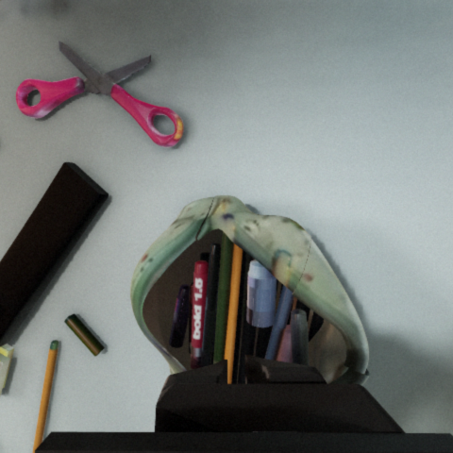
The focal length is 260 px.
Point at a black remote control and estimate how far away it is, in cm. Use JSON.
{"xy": [68, 192], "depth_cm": 22.1}
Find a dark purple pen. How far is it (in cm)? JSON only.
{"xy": [181, 322], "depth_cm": 19.8}
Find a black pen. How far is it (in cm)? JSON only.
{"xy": [209, 336], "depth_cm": 18.7}
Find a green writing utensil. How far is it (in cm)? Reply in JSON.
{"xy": [219, 353], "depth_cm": 18.8}
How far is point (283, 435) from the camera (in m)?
0.067
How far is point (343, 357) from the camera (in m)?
0.157
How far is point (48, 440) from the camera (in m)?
0.065
